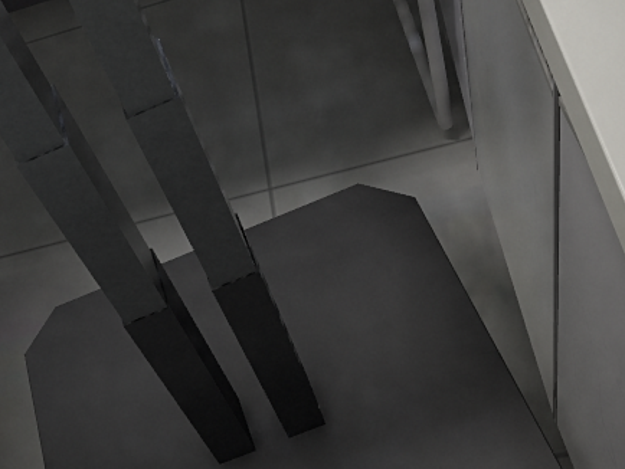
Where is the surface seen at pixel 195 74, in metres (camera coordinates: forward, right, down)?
(2.006, -0.242, -0.327)

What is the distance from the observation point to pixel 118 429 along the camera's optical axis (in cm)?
127.5

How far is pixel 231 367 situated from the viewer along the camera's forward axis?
4.260ft

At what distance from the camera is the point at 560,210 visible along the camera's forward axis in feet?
3.062

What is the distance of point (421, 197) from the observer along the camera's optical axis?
1.708 meters

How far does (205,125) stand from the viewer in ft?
6.281

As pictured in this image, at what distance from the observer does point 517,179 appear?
1.154 meters

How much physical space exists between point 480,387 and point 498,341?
0.315 m

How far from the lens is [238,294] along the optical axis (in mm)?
962

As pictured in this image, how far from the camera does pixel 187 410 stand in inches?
43.16

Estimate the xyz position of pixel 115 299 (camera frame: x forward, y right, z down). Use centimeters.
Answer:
(91.0, -18.7, 6.2)

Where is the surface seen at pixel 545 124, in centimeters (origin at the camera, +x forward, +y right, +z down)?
(90.3, 20.0, -9.5)

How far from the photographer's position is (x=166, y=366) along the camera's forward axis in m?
1.015

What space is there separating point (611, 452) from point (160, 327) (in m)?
0.467
